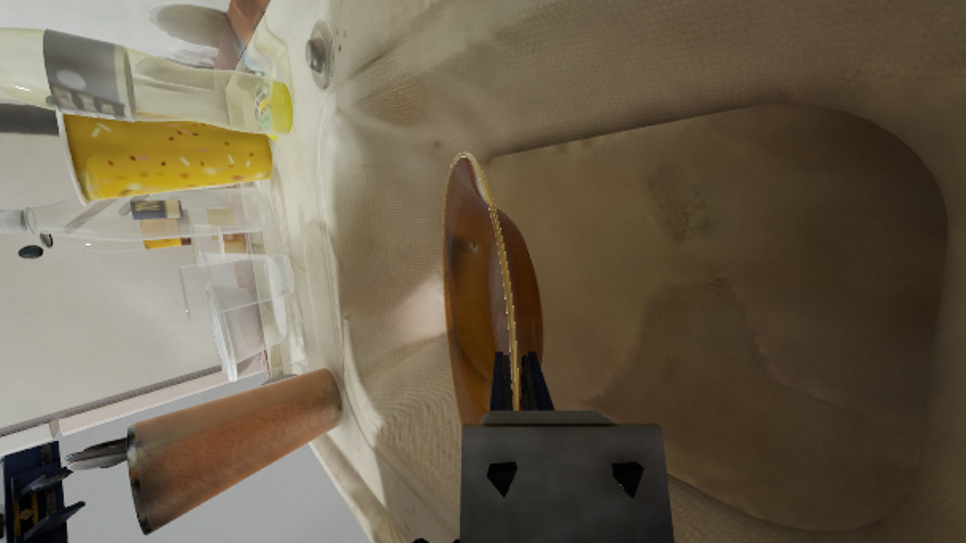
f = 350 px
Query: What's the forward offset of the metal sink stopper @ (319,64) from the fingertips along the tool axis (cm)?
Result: 17.0
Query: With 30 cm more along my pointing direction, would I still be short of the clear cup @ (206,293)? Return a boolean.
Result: false
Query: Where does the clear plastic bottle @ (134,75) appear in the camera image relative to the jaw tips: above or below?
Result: above
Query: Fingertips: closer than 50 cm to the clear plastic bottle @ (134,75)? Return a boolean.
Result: true
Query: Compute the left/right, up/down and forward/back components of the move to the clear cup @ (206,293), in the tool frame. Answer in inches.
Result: left 13.7; down 1.7; forward 9.7
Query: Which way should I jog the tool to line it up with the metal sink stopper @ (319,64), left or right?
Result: left
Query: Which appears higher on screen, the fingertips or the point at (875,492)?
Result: the fingertips
